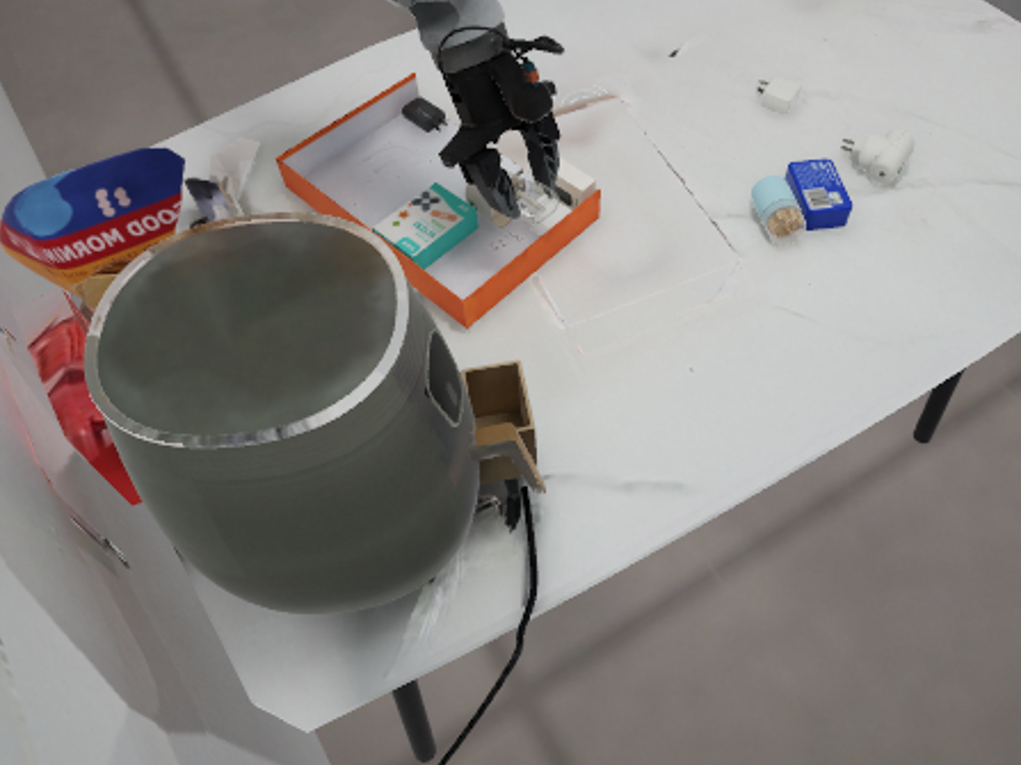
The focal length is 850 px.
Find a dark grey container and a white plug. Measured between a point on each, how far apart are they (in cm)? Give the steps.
Dark grey container: at (231, 435), depth ≈ 50.5 cm
White plug: at (894, 147), depth ≈ 101.7 cm
Gap across the image ≈ 65.4 cm
Depth gap = 101.7 - 50.5 = 51.2 cm
Distance = √(gap across the image² + depth gap²) = √(65.4² + 51.2²) = 83.1 cm
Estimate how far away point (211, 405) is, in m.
0.52
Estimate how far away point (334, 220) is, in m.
0.60
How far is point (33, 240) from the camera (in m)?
0.80
